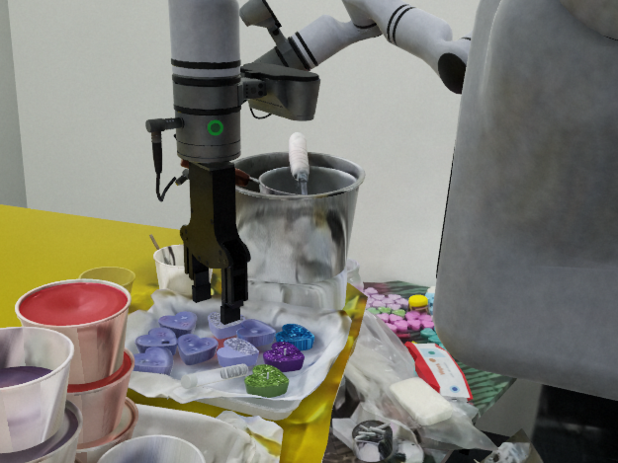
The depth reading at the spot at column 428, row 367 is 1410 millimetres.
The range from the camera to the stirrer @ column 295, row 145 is 769 millimetres.
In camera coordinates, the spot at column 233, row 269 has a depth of 612 millimetres.
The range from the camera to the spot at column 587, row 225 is 356 millimetres.
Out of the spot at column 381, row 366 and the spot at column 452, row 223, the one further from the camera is the spot at column 381, row 366.
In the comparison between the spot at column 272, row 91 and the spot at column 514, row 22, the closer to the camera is the spot at column 514, row 22.
